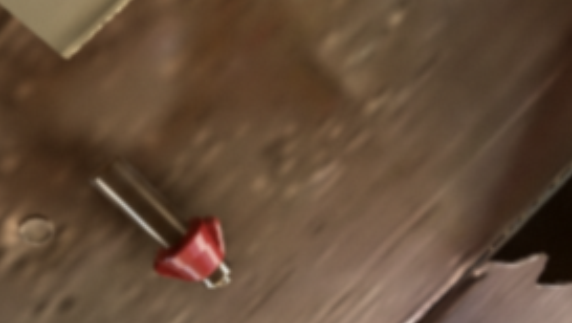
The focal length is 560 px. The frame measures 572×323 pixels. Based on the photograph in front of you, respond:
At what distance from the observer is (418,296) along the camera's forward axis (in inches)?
8.84

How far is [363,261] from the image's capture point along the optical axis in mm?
212

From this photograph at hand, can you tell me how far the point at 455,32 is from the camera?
18.5 centimetres

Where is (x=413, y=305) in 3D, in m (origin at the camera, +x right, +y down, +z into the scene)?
(0.055, 0.060, 0.226)

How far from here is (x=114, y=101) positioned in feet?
0.561

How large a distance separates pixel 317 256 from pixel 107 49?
0.099 metres

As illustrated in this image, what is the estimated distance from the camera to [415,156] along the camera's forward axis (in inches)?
7.86

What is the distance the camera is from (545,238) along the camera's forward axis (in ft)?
0.685

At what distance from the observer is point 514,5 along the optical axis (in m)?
0.186

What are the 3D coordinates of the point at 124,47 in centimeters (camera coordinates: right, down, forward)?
(-4.3, -3.2, 16.6)

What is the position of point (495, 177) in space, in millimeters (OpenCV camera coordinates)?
(84, 6, 211)

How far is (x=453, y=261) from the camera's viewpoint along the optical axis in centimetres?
22.2

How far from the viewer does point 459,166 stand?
205 mm
